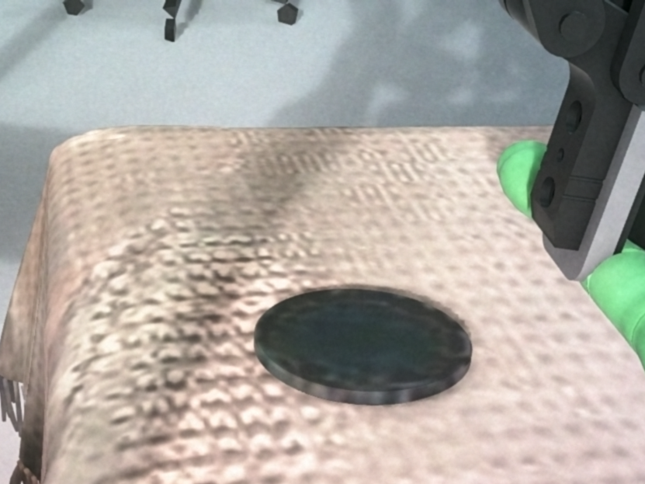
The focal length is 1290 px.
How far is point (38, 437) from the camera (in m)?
0.48
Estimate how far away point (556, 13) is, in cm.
22.4
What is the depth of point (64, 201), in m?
0.46
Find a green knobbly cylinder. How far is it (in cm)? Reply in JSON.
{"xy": [628, 295], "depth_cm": 24.1}
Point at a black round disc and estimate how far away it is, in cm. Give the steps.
Position in the image: (347, 356)
Endpoints: (253, 340), (471, 353)
Size in pixels = √((471 − 253)² + (353 − 340)²) = 218 px
Physical size ≈ 5.8 cm
Distance = focal length × physical size ÷ size in pixels = 1290 × 5.8 ÷ 218 = 34.3 cm
